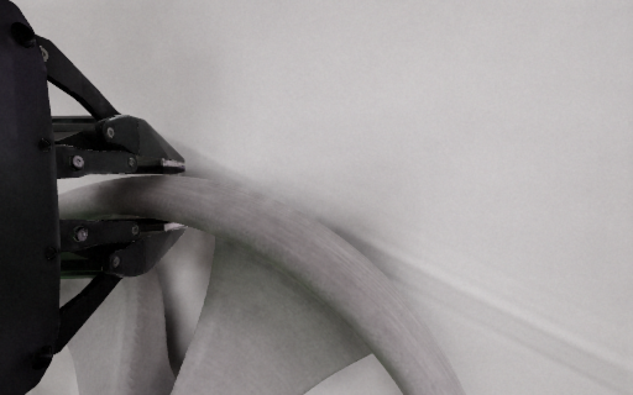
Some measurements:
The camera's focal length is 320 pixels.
Determine whether the spot at pixel x=595, y=73 is positioned at a distance of less than 50 millimetres from the camera. True or false? Answer: False
How far back from the lens is the spot at pixel x=90, y=380, in mm? Answer: About 158 millimetres
dist the spot at pixel x=287, y=174 to the spot at pixel x=314, y=270, in mm? Answer: About 60 millimetres
Estimate the camera's range to the spot at pixel x=325, y=242. Answer in mm. Answer: About 119 millimetres
